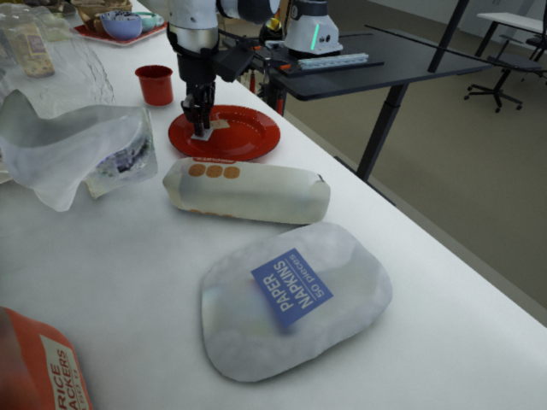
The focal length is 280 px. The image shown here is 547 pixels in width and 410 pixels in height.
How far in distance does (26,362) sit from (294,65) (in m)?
1.01

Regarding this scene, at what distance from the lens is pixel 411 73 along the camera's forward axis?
1.08 metres

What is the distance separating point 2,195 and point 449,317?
0.74 m

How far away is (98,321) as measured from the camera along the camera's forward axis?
1.169 ft

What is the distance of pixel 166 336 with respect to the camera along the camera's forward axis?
352 millimetres

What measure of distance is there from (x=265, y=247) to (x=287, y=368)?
6.43 inches

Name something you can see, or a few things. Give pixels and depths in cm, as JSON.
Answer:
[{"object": "translucent plastic packaging", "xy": [55, 160], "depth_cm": 33.1}, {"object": "blue bowl", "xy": [119, 30], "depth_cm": 104.5}, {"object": "biscuit packet", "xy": [244, 192], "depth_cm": 45.1}, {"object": "red cup", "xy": [152, 83], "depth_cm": 71.3}]

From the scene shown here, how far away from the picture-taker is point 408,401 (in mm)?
326

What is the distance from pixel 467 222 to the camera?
1.88 m

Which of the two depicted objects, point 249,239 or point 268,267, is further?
point 249,239

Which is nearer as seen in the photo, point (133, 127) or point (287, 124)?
point (133, 127)

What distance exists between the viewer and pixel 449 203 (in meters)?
2.00

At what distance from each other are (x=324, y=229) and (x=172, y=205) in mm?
272

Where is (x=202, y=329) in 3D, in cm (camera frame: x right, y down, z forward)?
(-9.1, 15.8, 36.1)

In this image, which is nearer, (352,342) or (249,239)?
(352,342)

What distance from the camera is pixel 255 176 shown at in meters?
0.47

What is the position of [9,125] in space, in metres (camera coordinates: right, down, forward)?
(-0.285, -0.085, 0.307)

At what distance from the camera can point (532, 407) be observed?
0.33 meters
